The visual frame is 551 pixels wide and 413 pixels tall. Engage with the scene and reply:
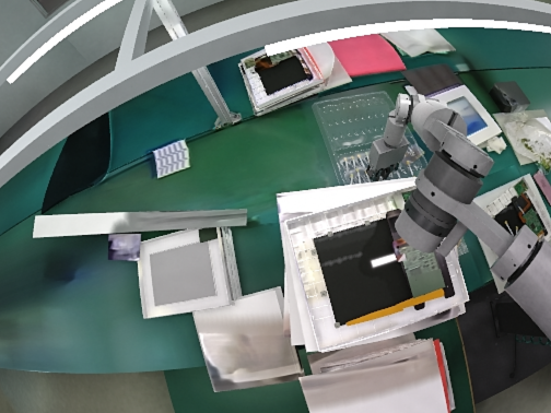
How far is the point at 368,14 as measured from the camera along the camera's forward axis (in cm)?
29.9

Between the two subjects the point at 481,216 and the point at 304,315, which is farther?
the point at 304,315

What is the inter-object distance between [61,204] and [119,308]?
26.70 inches

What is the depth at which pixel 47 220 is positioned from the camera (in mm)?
988

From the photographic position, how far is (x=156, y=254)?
854 millimetres

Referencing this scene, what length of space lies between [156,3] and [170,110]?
658 millimetres

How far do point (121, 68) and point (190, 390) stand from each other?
0.98 metres

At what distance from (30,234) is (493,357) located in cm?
237.5

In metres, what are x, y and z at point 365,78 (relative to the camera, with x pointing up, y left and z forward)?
(0.531, -0.362, 1.031)

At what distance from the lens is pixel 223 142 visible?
3.431 feet

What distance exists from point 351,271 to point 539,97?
54.17 inches

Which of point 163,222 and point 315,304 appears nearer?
point 315,304

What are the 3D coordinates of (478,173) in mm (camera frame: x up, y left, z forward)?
(39, -214, 243)

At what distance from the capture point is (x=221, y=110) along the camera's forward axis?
38.83 inches

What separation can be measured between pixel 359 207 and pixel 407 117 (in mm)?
218

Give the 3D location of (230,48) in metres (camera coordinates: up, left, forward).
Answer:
(0.203, 0.059, 0.320)

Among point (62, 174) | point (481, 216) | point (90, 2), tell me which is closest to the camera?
point (481, 216)

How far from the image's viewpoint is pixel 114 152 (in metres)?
1.16

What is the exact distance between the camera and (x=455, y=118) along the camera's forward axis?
0.33 meters

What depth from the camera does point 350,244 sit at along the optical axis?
0.51 meters

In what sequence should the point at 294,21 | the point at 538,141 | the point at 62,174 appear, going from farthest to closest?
the point at 62,174 → the point at 538,141 → the point at 294,21

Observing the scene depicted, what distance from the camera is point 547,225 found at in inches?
27.20

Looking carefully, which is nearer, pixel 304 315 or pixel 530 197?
pixel 304 315
